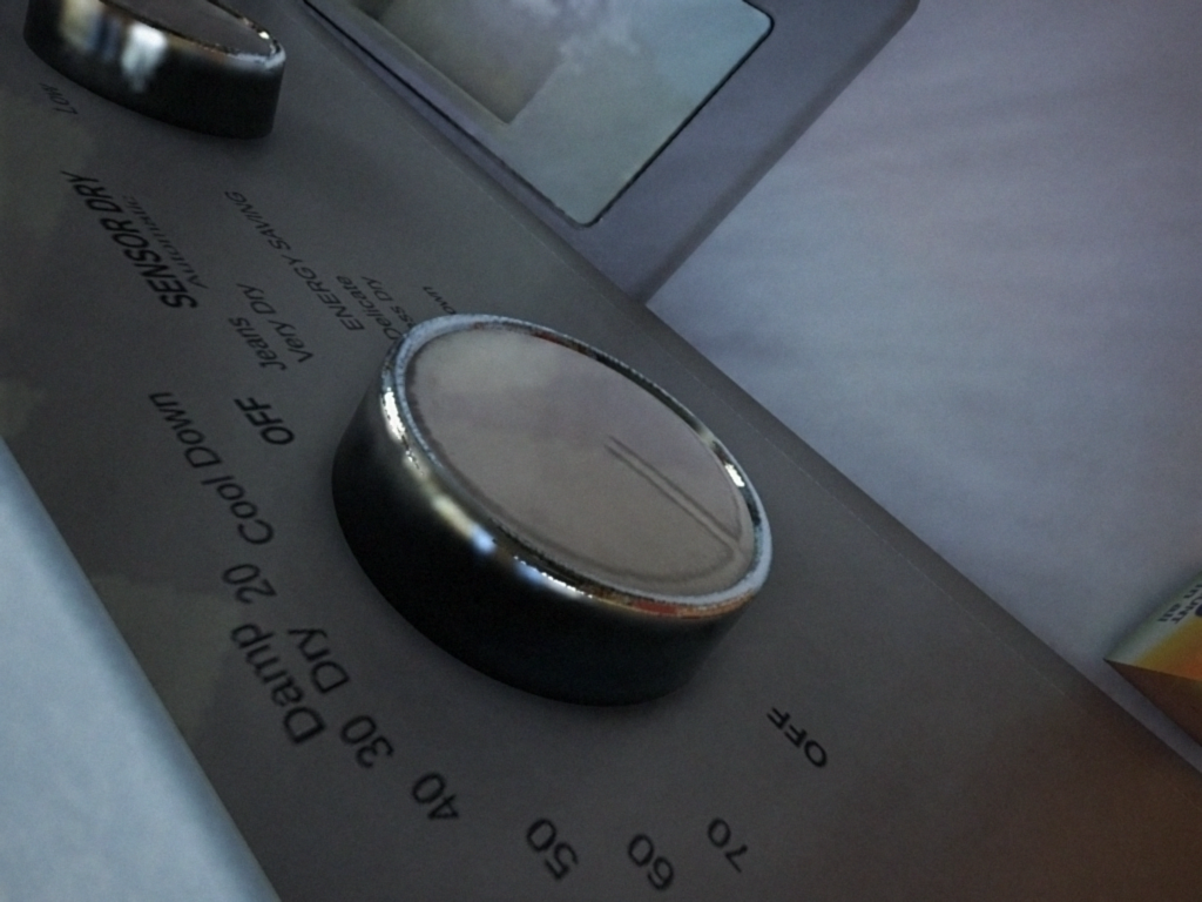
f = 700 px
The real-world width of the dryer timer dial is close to 5.8cm.
